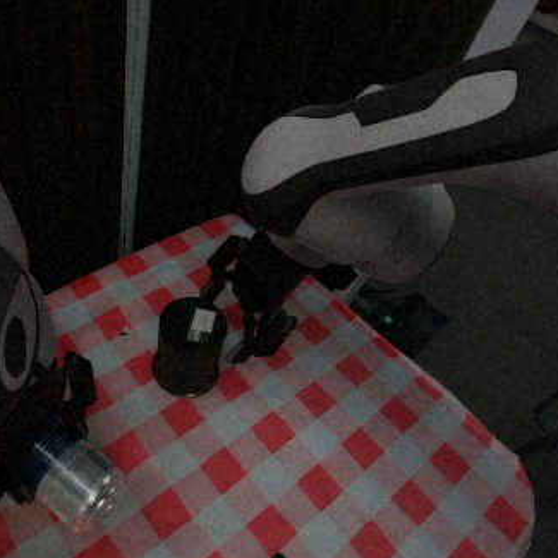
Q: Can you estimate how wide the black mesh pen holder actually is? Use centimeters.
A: 7.6 cm
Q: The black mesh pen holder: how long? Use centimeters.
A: 12.9 cm
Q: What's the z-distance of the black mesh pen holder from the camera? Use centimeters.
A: 58.7 cm
